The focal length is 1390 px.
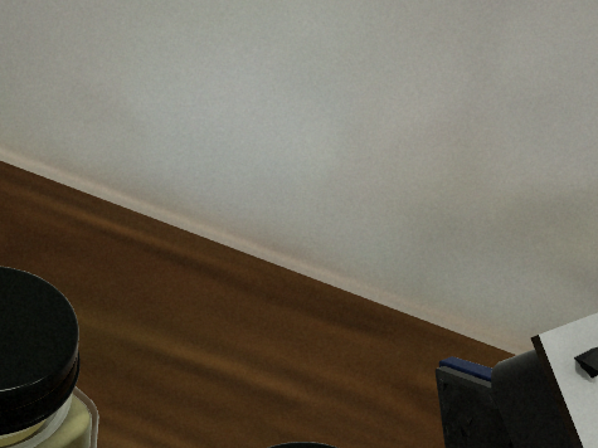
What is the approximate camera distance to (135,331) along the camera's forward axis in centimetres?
45.7

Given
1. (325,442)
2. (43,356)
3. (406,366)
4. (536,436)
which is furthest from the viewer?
(406,366)

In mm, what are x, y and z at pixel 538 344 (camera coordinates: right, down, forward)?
(31, 16, 180)

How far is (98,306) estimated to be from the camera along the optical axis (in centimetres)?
46.3

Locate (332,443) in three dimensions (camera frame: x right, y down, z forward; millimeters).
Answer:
(11, 69, 433)

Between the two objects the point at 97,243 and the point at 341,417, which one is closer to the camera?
the point at 341,417

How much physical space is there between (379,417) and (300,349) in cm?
3.7

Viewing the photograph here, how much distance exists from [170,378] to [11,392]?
15.6cm

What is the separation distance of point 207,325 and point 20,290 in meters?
0.157

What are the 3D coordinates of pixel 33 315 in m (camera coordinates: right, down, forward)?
(-0.058, 0.020, 0.306)

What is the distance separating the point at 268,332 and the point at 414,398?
5.4 cm

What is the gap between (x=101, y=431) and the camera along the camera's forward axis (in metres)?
0.424

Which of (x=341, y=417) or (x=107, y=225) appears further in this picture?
(x=107, y=225)

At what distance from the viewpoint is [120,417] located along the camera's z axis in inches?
16.89

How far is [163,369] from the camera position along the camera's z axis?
0.446 metres

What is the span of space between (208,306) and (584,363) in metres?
0.300

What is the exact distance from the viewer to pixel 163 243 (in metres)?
0.491

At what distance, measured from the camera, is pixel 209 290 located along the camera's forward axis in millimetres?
477

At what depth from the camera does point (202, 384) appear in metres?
0.444

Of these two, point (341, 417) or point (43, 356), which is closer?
point (43, 356)

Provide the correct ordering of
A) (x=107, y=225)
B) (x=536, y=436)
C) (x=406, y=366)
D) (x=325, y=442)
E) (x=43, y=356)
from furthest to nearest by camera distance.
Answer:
(x=107, y=225)
(x=406, y=366)
(x=325, y=442)
(x=43, y=356)
(x=536, y=436)

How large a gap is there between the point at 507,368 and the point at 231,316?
28.3cm

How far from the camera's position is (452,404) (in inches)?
11.60
